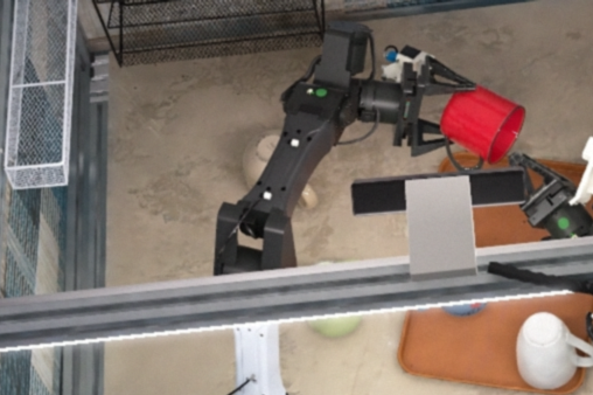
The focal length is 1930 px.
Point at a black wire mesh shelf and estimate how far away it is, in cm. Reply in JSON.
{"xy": [120, 27], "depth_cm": 287.4}
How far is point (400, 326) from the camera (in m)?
2.792
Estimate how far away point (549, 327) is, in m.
2.639
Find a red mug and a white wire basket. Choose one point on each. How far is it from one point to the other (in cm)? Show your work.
Red mug: pixel (495, 116), depth ≈ 256.0 cm
White wire basket: pixel (74, 9), depth ≈ 269.2 cm
Difference in the image plane ≈ 59.8 cm
Depth difference = 269.2 - 256.0 = 13.2 cm
Distance = sqrt(difference in the image plane^2 + depth difference^2) = sqrt(59.8^2 + 13.2^2) = 61.2 cm
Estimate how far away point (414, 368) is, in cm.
275.4
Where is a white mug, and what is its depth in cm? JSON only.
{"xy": [553, 369], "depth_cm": 266.0}
